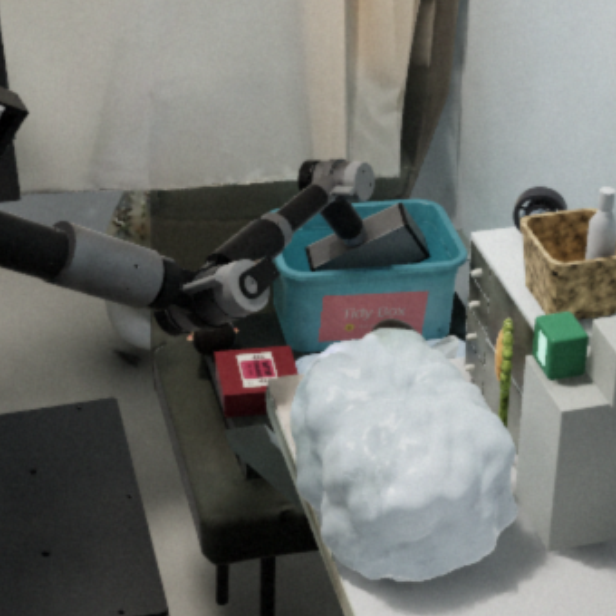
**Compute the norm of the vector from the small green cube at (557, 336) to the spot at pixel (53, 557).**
93 centimetres

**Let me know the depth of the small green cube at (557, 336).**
I'd say 146 centimetres.

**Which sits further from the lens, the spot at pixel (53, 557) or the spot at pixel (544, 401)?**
Farther: the spot at pixel (53, 557)

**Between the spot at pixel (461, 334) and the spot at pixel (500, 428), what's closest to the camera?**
The spot at pixel (500, 428) is closer.

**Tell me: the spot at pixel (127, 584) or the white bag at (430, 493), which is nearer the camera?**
Closer: the white bag at (430, 493)

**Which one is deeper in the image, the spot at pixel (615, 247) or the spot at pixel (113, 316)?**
I'd go with the spot at pixel (113, 316).

